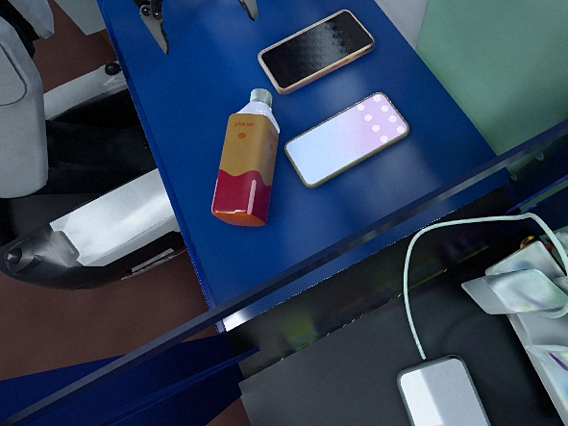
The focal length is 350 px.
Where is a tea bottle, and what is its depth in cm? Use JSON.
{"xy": [243, 168], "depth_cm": 41.7}
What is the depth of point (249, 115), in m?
0.441
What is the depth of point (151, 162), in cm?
105.6
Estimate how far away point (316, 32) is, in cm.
52.3
